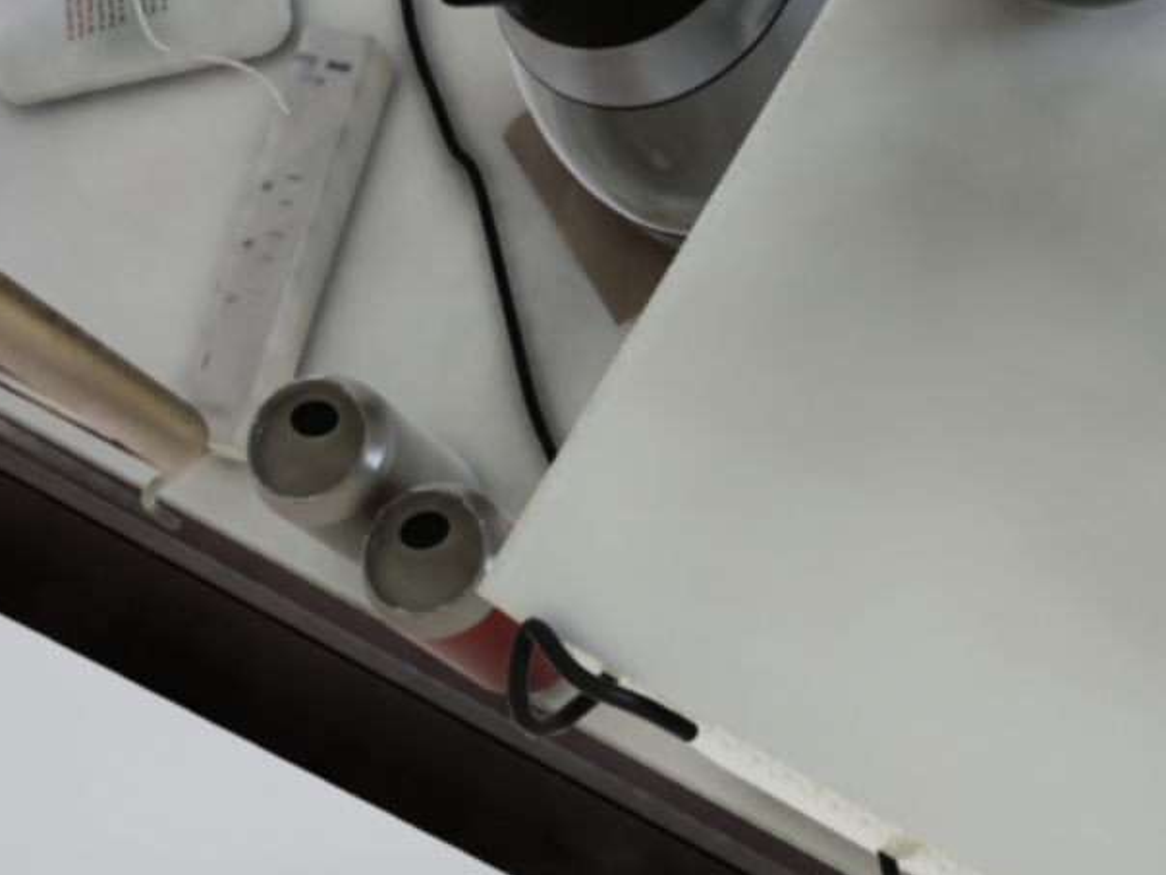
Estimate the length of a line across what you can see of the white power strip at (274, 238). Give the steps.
Actual span ≈ 4.5 cm
Opposite edges: (237, 226), (331, 258)
Span in the image = √((331 - 237)² + (258 - 226)²) = 99 px
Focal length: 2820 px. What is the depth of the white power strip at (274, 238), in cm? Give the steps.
Depth = focal length × actual span / span in the image = 2820 × 4.5 / 99 = 128.2 cm
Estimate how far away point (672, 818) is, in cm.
187.8
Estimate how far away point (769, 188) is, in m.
0.929
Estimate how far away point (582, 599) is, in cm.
91.4
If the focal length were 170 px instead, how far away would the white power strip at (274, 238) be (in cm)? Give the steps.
Depth = focal length × actual span / span in the image = 170 × 4.5 / 99 = 7.7 cm
